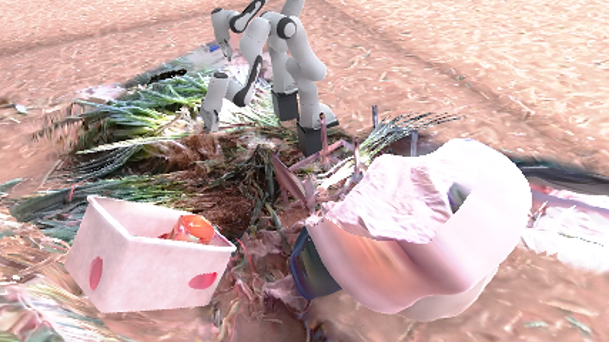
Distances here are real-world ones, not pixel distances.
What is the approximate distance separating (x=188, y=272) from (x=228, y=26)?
5.214 feet

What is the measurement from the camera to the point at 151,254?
1.622 meters

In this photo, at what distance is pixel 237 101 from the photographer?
219.8cm

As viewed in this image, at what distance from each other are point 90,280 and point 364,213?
1.002m

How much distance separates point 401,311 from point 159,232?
1085 millimetres

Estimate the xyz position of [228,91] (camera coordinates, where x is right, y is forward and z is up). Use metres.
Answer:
(-0.357, 2.212, 0.373)

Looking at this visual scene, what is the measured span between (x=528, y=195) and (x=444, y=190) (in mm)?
386

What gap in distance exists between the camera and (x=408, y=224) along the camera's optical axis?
1667 mm

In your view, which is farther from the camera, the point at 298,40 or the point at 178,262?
the point at 298,40

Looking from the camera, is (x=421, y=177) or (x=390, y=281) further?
(x=421, y=177)

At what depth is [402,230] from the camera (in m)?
1.647

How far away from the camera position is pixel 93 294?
1598mm

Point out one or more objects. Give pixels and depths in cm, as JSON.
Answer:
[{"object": "rack", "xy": [291, 178], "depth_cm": 219.5}, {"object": "green onion", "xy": [130, 150], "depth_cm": 289.6}, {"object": "white plastic basket", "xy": [113, 228], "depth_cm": 160.3}, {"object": "pale sackcloth", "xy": [404, 254], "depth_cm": 157.9}]

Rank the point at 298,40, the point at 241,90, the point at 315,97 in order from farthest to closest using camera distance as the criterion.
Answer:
the point at 315,97, the point at 298,40, the point at 241,90

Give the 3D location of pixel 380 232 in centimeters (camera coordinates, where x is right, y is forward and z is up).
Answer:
(27.2, 165.4, -22.3)

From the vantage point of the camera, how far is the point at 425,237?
5.242ft

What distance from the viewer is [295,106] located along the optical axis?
125.01 inches

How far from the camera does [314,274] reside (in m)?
1.810
